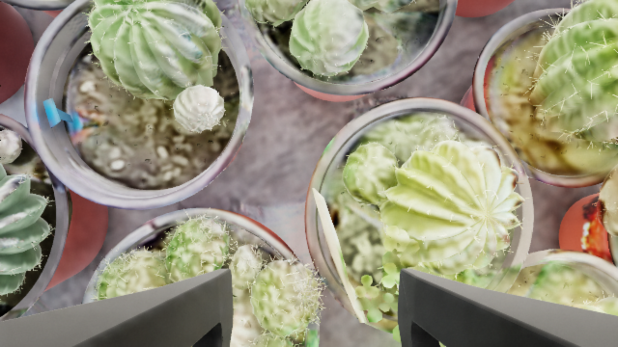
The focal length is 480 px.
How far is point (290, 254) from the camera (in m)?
0.232
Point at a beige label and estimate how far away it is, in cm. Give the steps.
Pixel: (328, 229)
Edges: (314, 187), (360, 322)
Size in pixels = √((360 − 314)² + (322 − 187)²) = 143 px
Actual size ≈ 6.4 cm
Depth = focal length × actual size ÷ size in pixels = 480 × 6.4 ÷ 143 = 21.5 cm
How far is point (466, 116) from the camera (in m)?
0.244
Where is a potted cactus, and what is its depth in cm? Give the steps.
Pixel: (101, 82)
Edges: (24, 105), (252, 105)
Size in pixels = 252 − 24 = 228 px
Actual size ≈ 11.5 cm
Depth = focal length × actual size ÷ size in pixels = 480 × 11.5 ÷ 228 = 24.2 cm
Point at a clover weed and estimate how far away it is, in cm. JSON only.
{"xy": [391, 265], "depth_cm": 19.1}
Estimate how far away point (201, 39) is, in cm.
21.5
